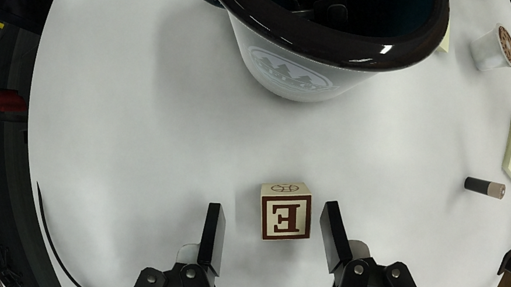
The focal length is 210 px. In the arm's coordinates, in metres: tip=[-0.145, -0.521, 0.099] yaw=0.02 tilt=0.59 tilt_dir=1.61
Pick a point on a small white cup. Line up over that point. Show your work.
Small white cup: pixel (487, 56)
Spot straight below the gripper: (272, 195)
Error right in the image ≈ 0.219 m
Error up in the image ≈ 0.121 m
Image right, in the arm's axes = (cos(yaw), sin(yaw)) = (cos(0.02), sin(0.02)) = (1.000, 0.020)
Image up, in the arm's axes = (-sin(yaw), cos(yaw)) = (-0.020, 1.000)
Move = error right × image right + error up × image up = 0.219 × (1.000, 0.020) + 0.121 × (-0.020, 1.000) = (0.217, 0.125) m
Goal = tip + move = (-0.145, -0.521) + (0.217, 0.125) = (0.072, -0.396) m
Distance to move = √(0.217² + 0.125²) = 0.250 m
Lined up to begin with (within 0.02 m)? 0.250 ≥ 0.02, so no
